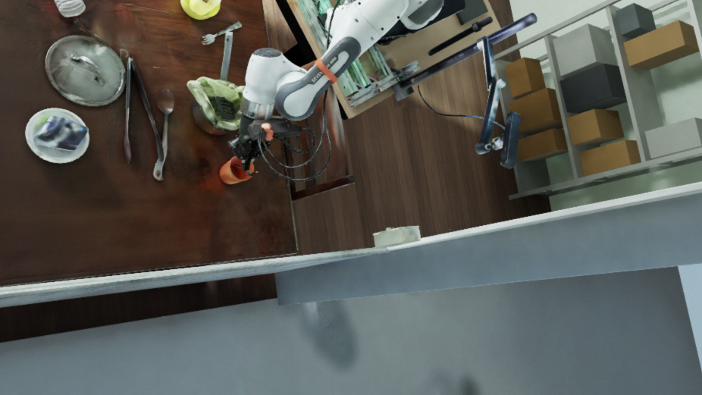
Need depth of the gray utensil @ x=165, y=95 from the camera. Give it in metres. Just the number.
1.56

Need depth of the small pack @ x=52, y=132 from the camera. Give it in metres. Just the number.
1.30

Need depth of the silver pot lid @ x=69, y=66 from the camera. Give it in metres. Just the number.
1.40

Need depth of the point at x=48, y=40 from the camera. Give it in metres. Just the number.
1.40

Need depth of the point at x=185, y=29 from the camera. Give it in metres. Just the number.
1.64

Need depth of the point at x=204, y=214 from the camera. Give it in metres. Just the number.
1.56

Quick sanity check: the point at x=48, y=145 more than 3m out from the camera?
No.

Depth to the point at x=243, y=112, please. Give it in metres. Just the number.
1.45

